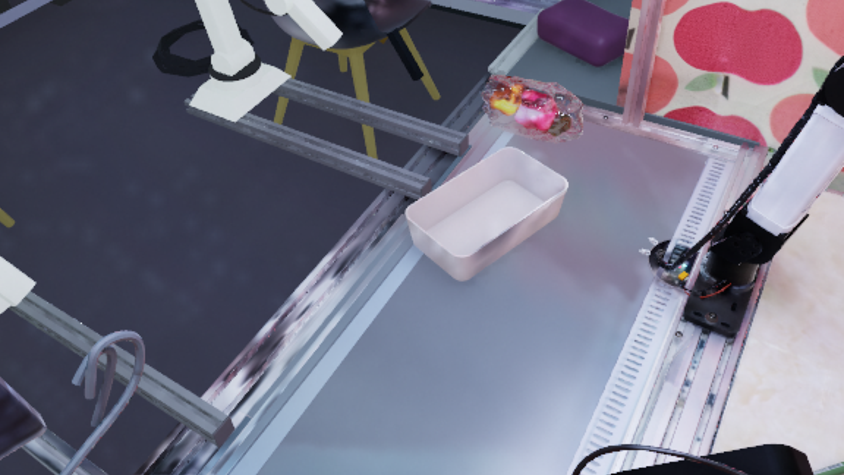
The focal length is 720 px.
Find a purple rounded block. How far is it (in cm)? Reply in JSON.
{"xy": [598, 41], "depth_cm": 139.0}
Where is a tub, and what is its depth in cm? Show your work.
Position in the image: (519, 192)
Opposite edges: (423, 253), (546, 166)
Size in pixels = sqrt((546 - 423)^2 + (253 - 166)^2) = 151 px
Real size: about 24.0 cm
Distance = focal length * real size / size in pixels = 720 * 24.0 / 151 = 114.4 cm
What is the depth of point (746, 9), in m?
1.102
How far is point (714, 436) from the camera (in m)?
0.858
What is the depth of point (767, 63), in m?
1.133
